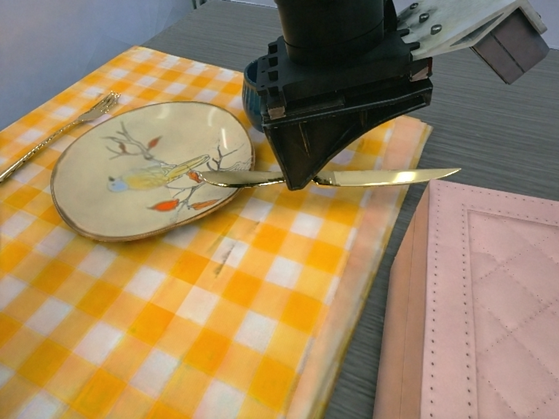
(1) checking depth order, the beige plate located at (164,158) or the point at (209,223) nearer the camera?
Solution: The point at (209,223).
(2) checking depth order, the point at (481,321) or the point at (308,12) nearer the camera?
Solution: The point at (481,321).
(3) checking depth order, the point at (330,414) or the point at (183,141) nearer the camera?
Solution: The point at (330,414).
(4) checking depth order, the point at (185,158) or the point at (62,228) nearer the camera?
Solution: The point at (62,228).
